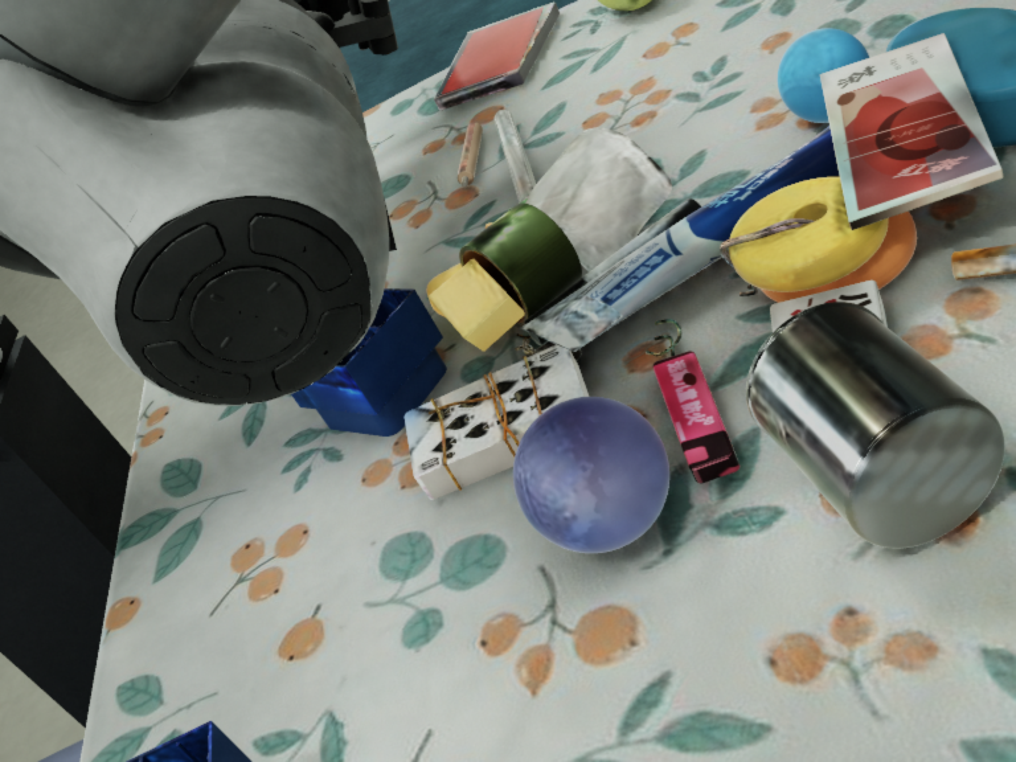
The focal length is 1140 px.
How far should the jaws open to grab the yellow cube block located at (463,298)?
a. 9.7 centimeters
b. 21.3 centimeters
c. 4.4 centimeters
c
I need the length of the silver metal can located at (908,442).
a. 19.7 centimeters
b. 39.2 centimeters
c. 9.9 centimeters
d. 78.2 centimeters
c
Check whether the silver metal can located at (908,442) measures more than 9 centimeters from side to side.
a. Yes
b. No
b
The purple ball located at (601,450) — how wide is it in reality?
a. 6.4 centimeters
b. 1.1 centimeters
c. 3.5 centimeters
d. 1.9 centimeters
a
